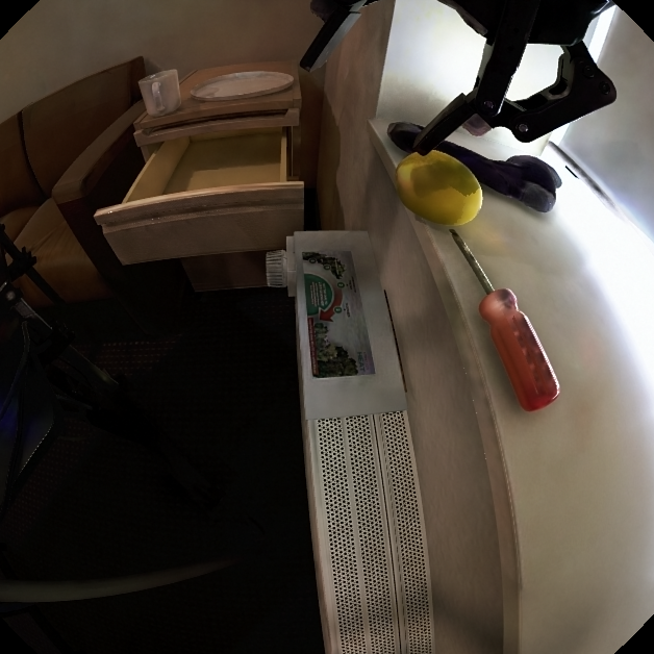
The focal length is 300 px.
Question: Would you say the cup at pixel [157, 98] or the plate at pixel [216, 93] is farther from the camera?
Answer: plate

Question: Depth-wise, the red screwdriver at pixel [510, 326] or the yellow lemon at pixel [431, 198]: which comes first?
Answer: red screwdriver

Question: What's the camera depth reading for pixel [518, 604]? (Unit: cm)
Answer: 9.4

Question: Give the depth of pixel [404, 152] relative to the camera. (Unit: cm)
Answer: 31.8

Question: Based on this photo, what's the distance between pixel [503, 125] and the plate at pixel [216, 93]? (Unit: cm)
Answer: 74.2

